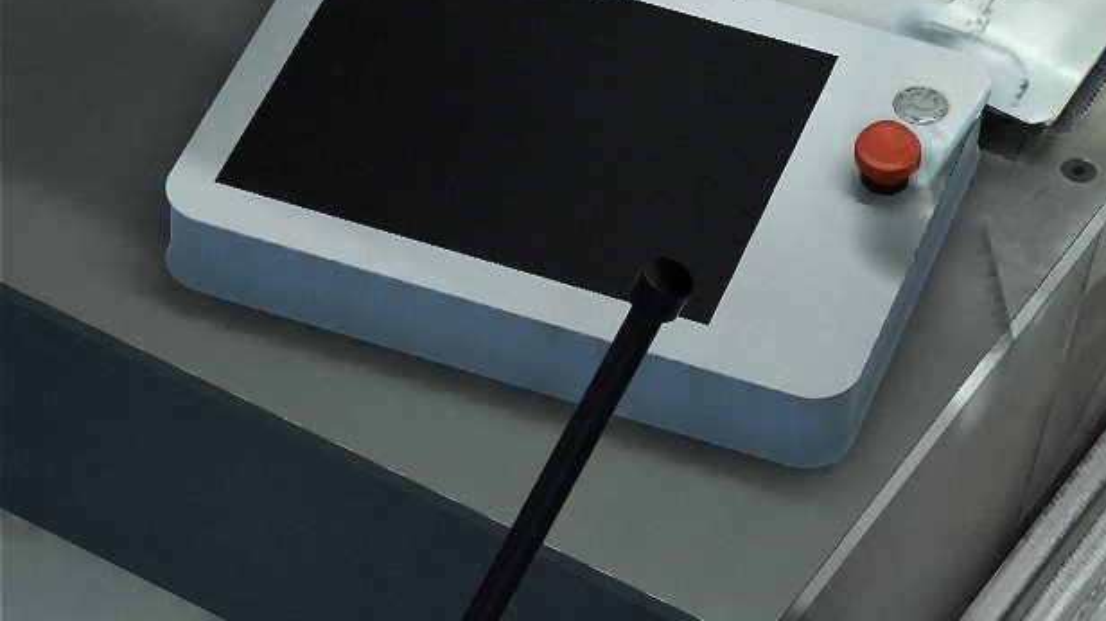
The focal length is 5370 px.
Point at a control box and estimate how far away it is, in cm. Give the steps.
Pixel: (528, 70)
Opposite edges: (233, 69), (927, 274)
Size in the image = sqrt((927 - 233)^2 + (274 - 69)^2) = 724 px
Real size ≈ 32.8 cm
Depth = focal length * real size / size in the image = 5370 * 32.8 / 724 = 243.3 cm
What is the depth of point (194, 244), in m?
2.356
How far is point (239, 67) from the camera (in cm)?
241.4
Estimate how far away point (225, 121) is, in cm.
238.8
